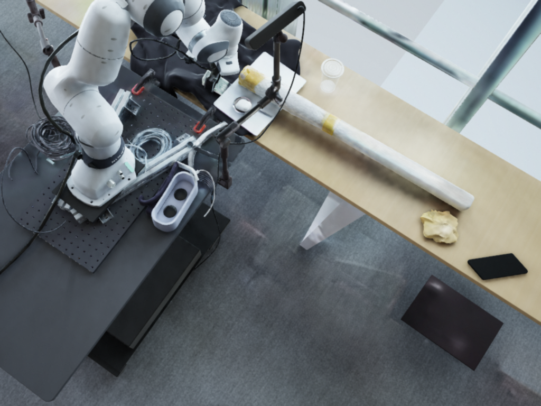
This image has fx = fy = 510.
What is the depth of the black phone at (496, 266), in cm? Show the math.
True size ≈ 16.4 cm
Opposite edges: (474, 270), (521, 262)
Apparent size = sqrt((521 - 474)^2 + (270 - 262)^2) = 48 px
Distance = focal length * true size / apparent size = 510 * 16.4 / 48 = 174.2 cm
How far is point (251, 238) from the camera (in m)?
2.390
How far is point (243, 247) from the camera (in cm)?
237.2
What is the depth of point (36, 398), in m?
2.101
